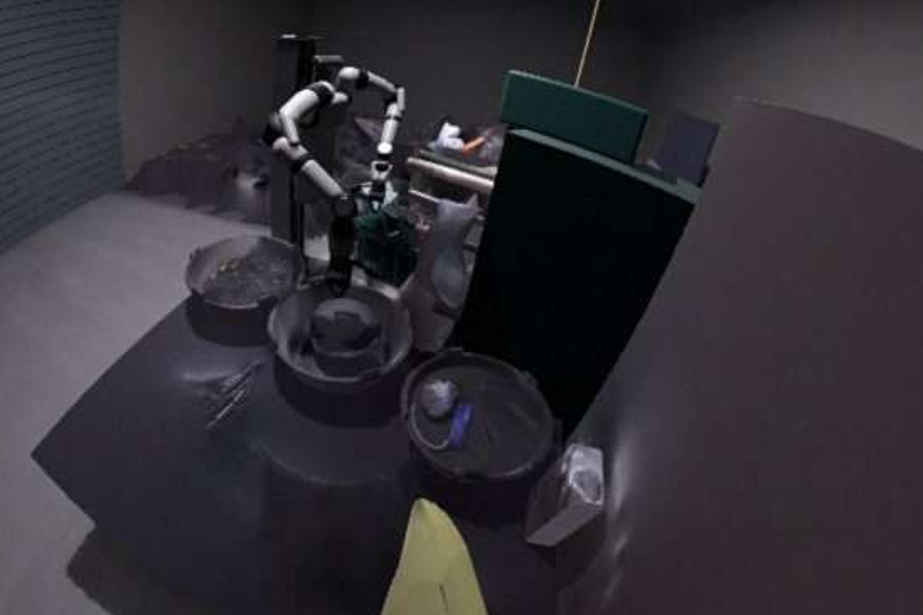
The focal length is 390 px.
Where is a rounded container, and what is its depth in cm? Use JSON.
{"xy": [356, 341], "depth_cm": 104.6}
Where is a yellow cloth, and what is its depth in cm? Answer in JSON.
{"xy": [433, 587], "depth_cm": 49.5}
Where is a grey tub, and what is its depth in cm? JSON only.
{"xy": [196, 268], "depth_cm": 104.7}
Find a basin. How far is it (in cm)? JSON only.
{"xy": [426, 369], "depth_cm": 98.6}
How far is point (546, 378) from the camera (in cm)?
111.6
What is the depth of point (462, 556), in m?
0.55
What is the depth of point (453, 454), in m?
0.82
